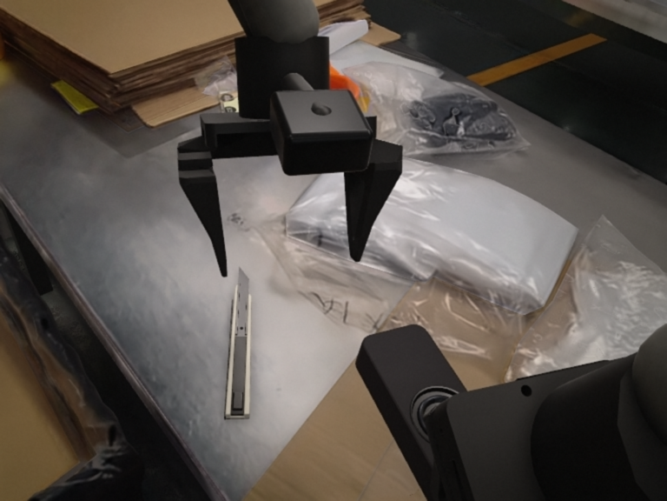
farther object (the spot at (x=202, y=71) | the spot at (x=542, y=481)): The spot at (x=202, y=71).
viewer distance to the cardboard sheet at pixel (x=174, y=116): 0.75 m.
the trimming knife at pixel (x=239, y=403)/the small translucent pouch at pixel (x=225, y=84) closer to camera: The trimming knife.
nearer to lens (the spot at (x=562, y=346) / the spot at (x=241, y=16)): The spot at (x=241, y=16).
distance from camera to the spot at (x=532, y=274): 0.57 m.
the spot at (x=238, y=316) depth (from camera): 0.51 m.
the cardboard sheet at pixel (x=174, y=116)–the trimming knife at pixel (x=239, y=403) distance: 0.45 m.
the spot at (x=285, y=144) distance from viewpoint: 0.24 m.
